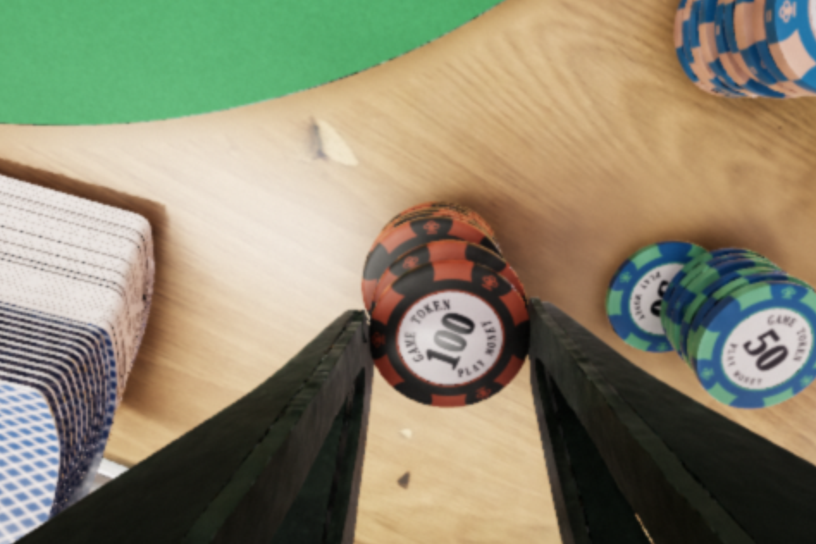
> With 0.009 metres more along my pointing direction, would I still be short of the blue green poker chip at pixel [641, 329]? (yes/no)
yes
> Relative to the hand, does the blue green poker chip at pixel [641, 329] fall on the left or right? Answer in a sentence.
To bring the tool in line with the blue green poker chip at pixel [641, 329], nudge it right.
